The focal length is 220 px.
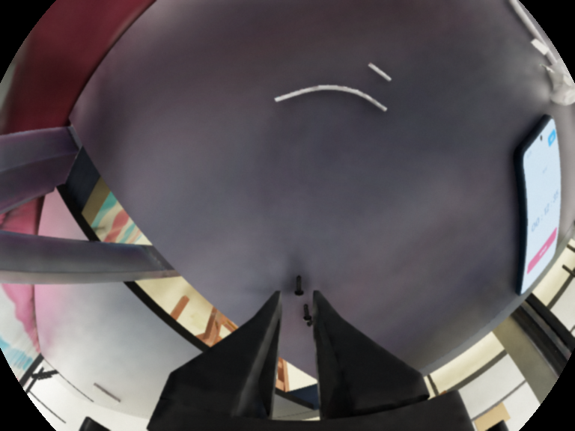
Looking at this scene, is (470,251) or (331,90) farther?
(470,251)

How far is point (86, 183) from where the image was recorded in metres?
0.106

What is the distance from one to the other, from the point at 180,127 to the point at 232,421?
0.108 meters

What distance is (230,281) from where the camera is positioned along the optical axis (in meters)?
0.116

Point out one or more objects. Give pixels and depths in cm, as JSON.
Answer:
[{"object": "small white scraps", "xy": [287, 96], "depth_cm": 8.0}, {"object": "phone", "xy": [529, 223], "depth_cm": 9.1}]

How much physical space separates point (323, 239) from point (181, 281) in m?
1.120

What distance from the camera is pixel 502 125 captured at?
0.079 meters

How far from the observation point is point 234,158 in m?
0.093

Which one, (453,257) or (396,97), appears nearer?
(396,97)

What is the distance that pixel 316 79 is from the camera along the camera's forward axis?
0.262 ft

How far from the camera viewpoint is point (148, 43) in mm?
70

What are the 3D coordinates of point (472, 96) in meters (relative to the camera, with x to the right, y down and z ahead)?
(0.101, -0.065, 0.075)

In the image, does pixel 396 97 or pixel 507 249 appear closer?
pixel 396 97

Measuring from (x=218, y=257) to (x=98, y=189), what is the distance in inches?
4.31

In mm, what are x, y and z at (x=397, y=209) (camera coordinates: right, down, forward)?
(55, -3, 100)

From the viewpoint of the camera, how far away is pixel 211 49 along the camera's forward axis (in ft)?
0.244

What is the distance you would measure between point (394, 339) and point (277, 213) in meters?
0.136

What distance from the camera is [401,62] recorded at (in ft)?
0.243
